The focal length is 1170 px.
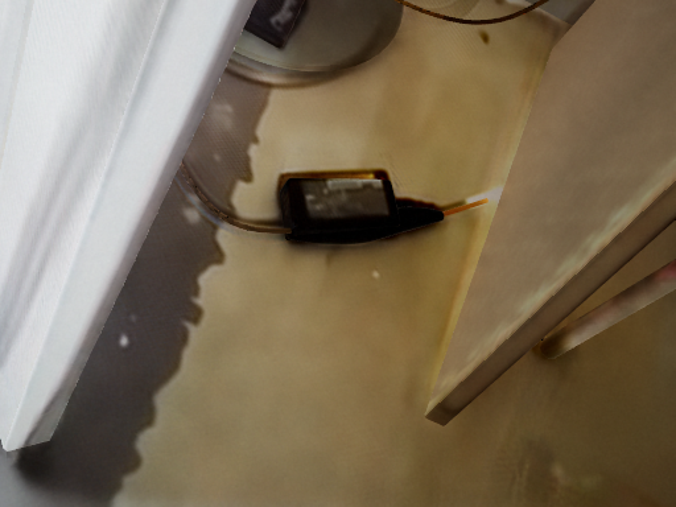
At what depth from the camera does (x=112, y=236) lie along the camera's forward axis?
22.40 inches

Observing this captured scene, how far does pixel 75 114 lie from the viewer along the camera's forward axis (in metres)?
0.533

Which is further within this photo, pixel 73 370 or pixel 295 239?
pixel 295 239

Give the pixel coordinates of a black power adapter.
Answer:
(367, 203)

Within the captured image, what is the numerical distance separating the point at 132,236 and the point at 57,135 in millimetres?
61

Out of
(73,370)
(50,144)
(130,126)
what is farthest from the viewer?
(73,370)

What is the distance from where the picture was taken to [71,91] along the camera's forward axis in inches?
20.99

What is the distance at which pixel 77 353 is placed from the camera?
715mm

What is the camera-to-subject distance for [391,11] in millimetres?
1217

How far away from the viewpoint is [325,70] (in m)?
1.159

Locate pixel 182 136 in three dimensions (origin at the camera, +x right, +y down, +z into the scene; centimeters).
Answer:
(-6.6, -4.9, 49.6)

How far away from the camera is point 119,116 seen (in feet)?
1.551

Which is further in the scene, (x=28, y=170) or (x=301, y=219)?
(x=301, y=219)

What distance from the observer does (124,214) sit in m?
0.549

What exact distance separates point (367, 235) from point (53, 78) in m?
0.557

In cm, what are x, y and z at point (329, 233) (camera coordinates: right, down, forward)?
(-0.8, -1.9, 107.7)

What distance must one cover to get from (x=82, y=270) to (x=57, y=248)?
25 mm

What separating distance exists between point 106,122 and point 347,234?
601mm
